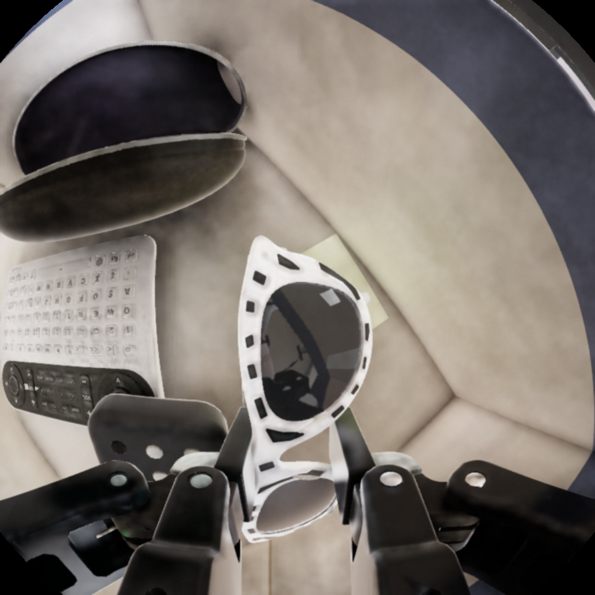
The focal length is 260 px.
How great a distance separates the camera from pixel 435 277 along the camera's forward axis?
0.083 metres

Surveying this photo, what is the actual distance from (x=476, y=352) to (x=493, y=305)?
3.1 centimetres

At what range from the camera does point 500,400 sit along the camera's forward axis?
0.276ft

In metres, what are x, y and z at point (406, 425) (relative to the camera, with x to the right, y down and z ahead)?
(0.061, 0.072, 0.126)

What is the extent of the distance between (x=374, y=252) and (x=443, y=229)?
4.4 centimetres

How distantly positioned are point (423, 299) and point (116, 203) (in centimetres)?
12.1

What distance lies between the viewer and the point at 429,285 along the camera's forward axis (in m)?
0.090

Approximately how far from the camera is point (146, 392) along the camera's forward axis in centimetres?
9.2

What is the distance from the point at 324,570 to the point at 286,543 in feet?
0.126

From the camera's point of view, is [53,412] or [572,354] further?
[53,412]

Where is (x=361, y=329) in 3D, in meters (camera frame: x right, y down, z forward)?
(0.021, 0.010, 0.083)

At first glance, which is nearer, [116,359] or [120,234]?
[116,359]

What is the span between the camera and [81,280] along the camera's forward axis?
9.6 centimetres

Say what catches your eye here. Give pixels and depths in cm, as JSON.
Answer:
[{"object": "white sunglasses", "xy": [314, 380], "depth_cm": 7.1}, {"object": "white keypad", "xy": [87, 304], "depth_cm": 9.5}, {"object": "black case", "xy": [157, 111], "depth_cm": 10.2}]

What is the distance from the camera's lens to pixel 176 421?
0.244ft

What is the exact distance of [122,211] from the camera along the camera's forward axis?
7.3 centimetres

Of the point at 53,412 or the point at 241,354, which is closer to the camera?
the point at 241,354

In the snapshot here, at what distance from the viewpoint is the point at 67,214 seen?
2.46 inches
